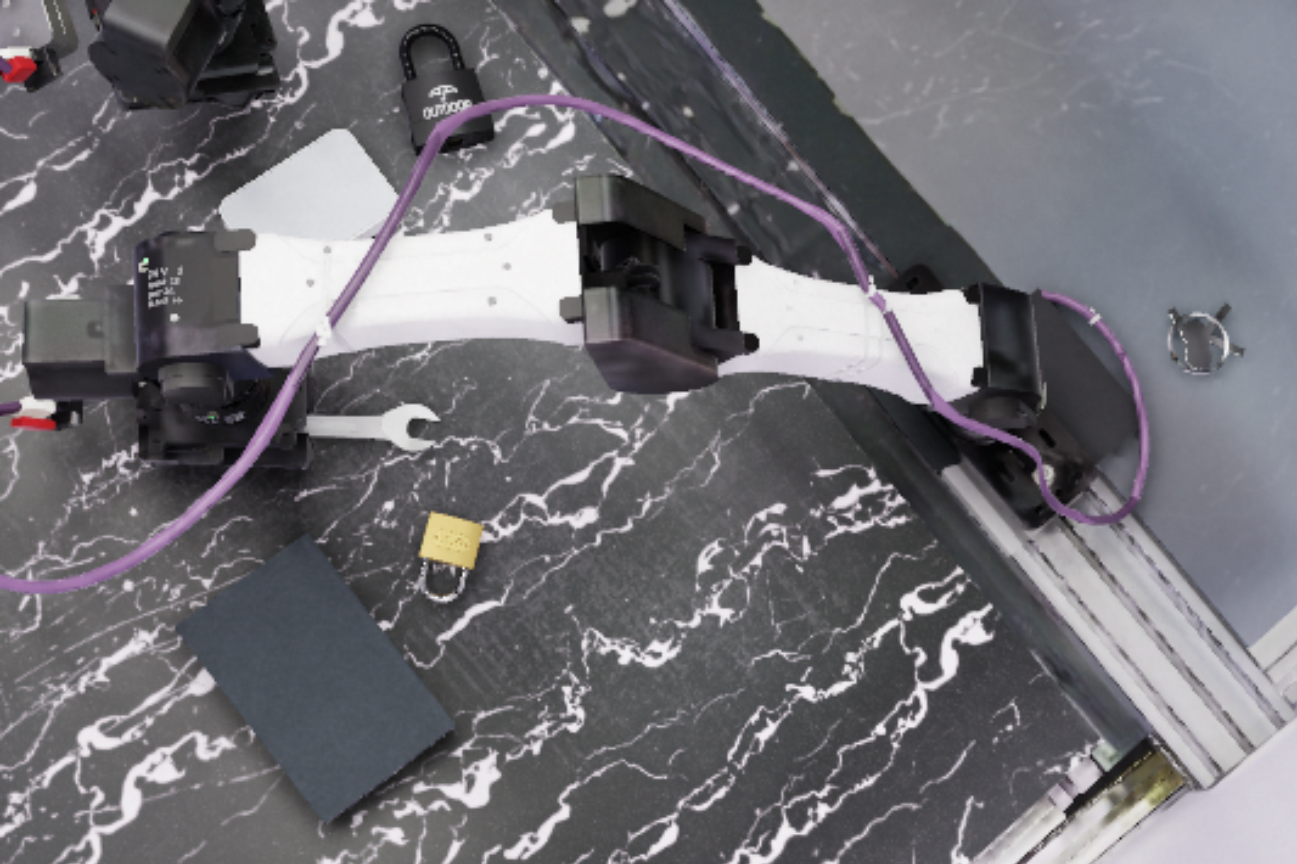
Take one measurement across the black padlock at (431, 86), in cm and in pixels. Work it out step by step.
True size ≈ 5.2 cm
Endpoints: (401, 93), (476, 78)
Size in pixels = sqrt((476 - 401)^2 + (93 - 78)^2) = 76 px
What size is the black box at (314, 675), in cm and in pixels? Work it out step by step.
True size ≈ 16.0 cm
Endpoints: (240, 579), (391, 775)
Size in pixels = sqrt((391 - 240)^2 + (775 - 579)^2) = 247 px
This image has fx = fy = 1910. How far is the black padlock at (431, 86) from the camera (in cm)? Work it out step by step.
Depth = focal length * true size / size in pixels = 1910 * 5.2 / 76 = 130.7 cm
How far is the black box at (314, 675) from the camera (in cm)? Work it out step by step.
Depth = focal length * true size / size in pixels = 1910 * 16.0 / 247 = 123.7 cm
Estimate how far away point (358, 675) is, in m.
1.239
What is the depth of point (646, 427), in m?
1.322
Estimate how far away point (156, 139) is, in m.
1.296
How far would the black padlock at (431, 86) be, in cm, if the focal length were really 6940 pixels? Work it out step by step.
Depth = focal length * true size / size in pixels = 6940 * 5.2 / 76 = 474.8 cm
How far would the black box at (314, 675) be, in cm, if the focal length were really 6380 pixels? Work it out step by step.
Depth = focal length * true size / size in pixels = 6380 * 16.0 / 247 = 413.3 cm
